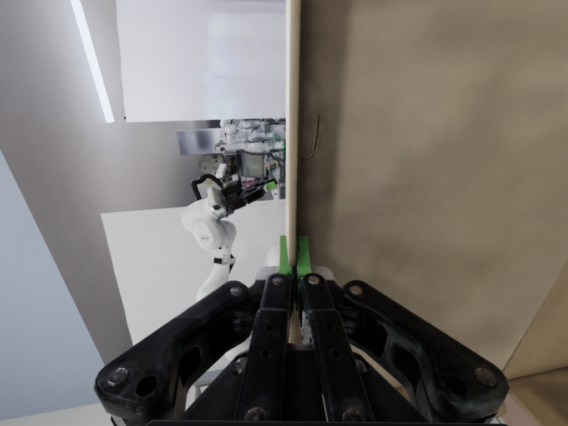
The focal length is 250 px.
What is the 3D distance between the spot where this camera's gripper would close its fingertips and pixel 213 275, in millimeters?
842

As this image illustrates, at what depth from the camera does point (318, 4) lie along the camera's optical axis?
0.12 meters

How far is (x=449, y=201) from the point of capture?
16.5 centimetres

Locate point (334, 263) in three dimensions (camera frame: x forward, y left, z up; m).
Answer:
(0.183, -0.036, -0.037)

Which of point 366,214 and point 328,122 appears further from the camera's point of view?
point 366,214

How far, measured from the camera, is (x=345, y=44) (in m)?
0.13

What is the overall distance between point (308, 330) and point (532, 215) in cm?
18.3

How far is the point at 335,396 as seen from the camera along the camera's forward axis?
6.8cm

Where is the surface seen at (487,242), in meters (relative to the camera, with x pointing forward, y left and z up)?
(0.180, -0.146, -0.021)

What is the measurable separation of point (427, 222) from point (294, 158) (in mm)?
117

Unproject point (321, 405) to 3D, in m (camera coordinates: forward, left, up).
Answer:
(0.072, -0.011, -0.055)

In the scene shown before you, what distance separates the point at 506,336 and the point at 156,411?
0.932 ft

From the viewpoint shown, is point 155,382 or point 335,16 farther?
point 335,16

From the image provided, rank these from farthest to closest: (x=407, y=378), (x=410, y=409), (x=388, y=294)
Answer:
(x=388, y=294)
(x=407, y=378)
(x=410, y=409)

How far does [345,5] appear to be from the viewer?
0.394 feet

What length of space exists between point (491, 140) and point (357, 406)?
164 mm

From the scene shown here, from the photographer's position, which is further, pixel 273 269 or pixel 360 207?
pixel 360 207

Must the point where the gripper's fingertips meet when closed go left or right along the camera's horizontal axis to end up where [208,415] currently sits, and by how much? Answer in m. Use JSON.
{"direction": "left", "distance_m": 0.026}

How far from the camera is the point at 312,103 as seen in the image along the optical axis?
0.451 ft

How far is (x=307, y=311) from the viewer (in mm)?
100

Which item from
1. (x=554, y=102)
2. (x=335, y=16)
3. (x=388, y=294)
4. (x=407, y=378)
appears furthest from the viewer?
(x=388, y=294)

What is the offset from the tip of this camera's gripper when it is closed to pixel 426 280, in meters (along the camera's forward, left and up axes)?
(0.031, -0.104, -0.028)

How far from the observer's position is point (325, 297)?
4.17 inches

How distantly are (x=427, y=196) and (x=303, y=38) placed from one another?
0.12m

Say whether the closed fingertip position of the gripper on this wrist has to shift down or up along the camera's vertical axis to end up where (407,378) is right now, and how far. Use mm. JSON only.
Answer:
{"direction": "down", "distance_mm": 38}

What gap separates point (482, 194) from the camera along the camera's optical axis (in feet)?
0.54

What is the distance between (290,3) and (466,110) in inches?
4.58
